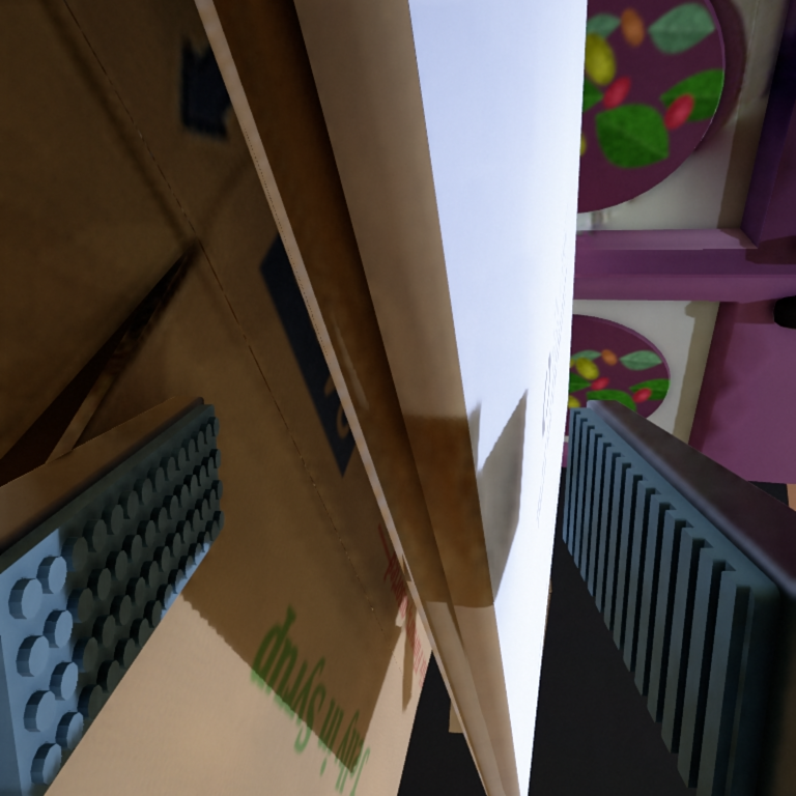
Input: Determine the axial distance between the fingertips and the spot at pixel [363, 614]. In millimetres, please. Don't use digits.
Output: One hundred thirty-seven millimetres.
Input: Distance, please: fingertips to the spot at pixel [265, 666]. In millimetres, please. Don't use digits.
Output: Ninety-eight millimetres.
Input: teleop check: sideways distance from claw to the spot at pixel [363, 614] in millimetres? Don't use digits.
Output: Sixteen millimetres to the left.
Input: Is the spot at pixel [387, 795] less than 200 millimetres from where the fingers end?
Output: No.
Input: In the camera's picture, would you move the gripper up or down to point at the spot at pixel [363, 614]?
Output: Down.
